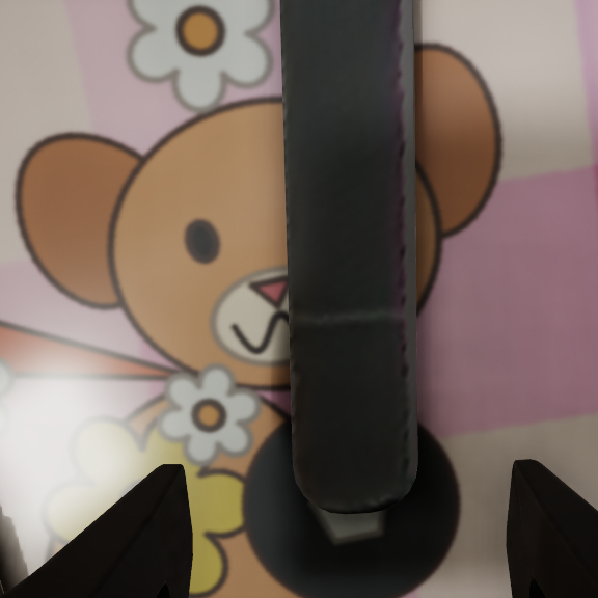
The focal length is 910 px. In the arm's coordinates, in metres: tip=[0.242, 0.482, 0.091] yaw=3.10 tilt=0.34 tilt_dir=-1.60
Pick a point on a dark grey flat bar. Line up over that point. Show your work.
Dark grey flat bar: pixel (372, 300)
Spot straight below the gripper: (350, 434)
Offset right in the picture ~ 0.003 m
Offset up in the picture ~ 0.021 m
Picture right, in the arm's axes = (cos(yaw), sin(yaw)) = (cos(3.10), sin(3.10)) = (-0.999, 0.042)
Picture up, in the arm's axes = (-sin(yaw), cos(yaw)) = (-0.042, -0.999)
Move = offset right * picture right + offset up * picture up = 0.003 * (-0.999, 0.042) + 0.021 * (-0.042, -0.999) = (-0.004, -0.021) m
New position = tip + move = (0.242, 0.482) + (-0.004, -0.021) = (0.238, 0.461) m
Distance to move = sqrt((-0.004)**2 + (-0.021)**2) = 0.021 m
Lined up already (within 0.02 m)? 0.021 >= 0.02, so no
